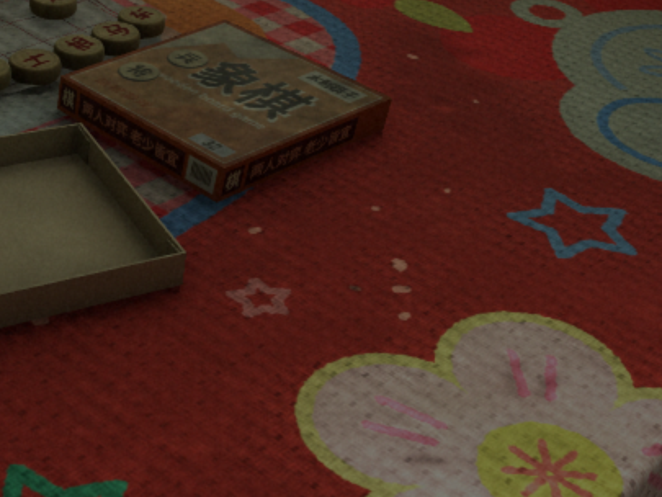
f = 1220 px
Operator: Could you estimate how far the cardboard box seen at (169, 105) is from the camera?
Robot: 62.4 cm.
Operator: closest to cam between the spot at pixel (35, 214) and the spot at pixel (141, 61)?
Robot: The spot at pixel (35, 214).
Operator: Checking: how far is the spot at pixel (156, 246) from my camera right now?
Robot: 54.3 cm.
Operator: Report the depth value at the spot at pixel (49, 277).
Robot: 52.0 cm.
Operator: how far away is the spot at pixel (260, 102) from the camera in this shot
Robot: 63.9 cm.
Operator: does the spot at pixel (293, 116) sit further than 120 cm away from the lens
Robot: No.
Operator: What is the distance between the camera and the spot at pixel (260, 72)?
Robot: 66.8 cm.
